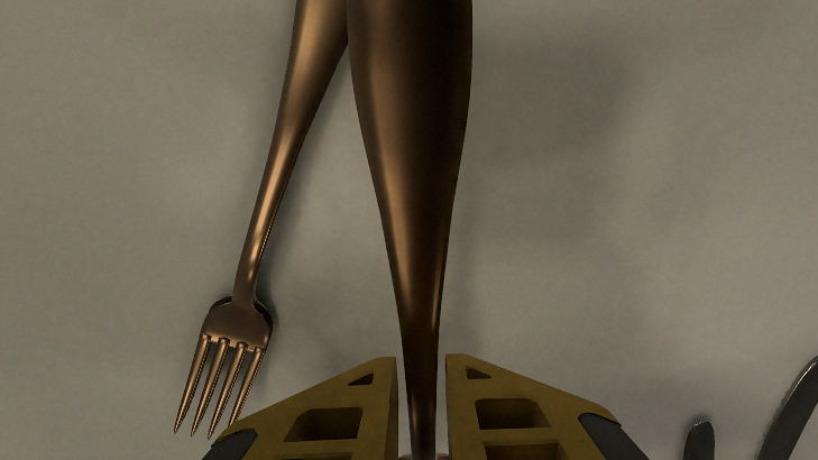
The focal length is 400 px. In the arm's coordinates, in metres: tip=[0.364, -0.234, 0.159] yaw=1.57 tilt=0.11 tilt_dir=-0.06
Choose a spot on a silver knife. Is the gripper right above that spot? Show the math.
Silver knife: pixel (792, 423)
Going straight down, the gripper lands at: (420, 225)
Gap right in the image ≈ 0.192 m
Gap up in the image ≈ -0.128 m
Image right, in the arm's axes = (cos(yaw), sin(yaw)) = (cos(1.57), sin(1.57)) = (0.001, 1.000)
Image up, in the arm's axes = (-sin(yaw), cos(yaw)) = (-1.000, 0.001)
Move = gap right * image right + gap up * image up = 0.192 * (0.001, 1.000) + (-0.128) * (-1.000, 0.001) = (0.128, 0.192) m
Goal = tip + move = (0.364, -0.234) + (0.128, 0.192) = (0.492, -0.042) m
Distance to move = sqrt(0.128^2 + 0.192^2) = 0.231 m
Lined up (within 0.02 m)? 0.231 >= 0.02, so no
